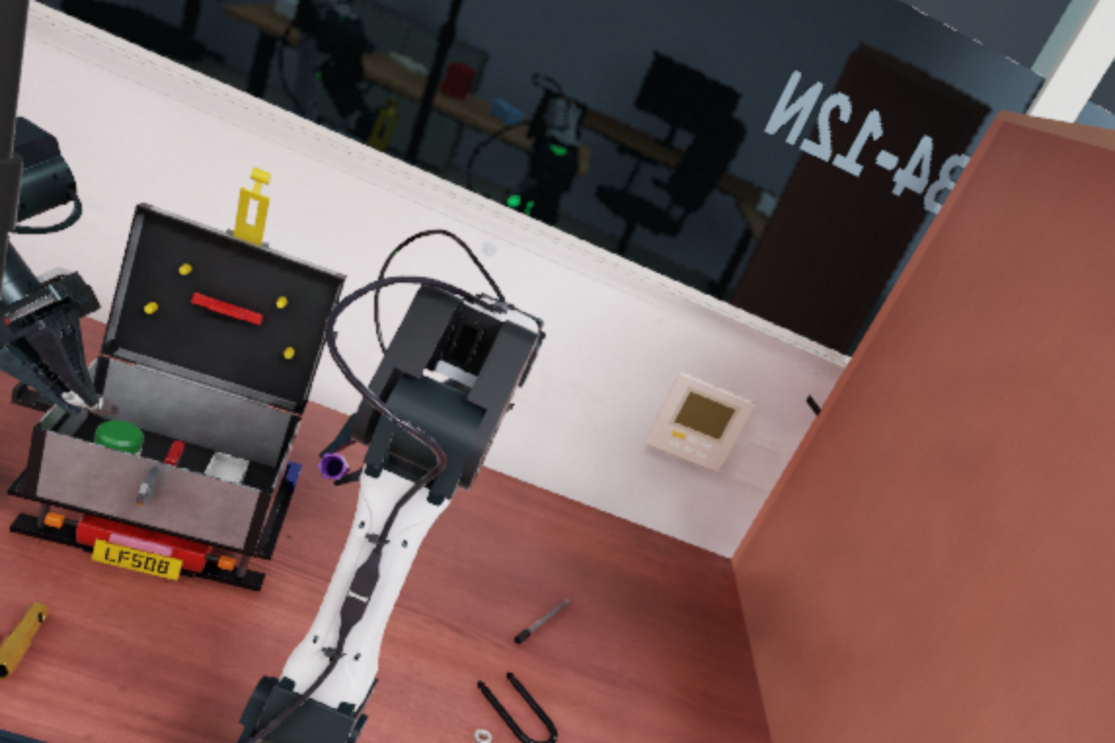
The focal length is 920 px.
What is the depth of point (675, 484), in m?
1.49
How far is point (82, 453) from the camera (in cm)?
88.3
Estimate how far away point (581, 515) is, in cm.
146.6
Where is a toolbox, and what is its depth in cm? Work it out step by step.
Position in the image: (242, 311)
Endpoints: (126, 522), (210, 226)
Size in pixels = √((210 - 126)² + (522 - 226)²) = 308 px
Real size ≈ 33.4 cm
Depth = focal length · real size / size in pixels = 920 · 33.4 / 308 = 99.8 cm
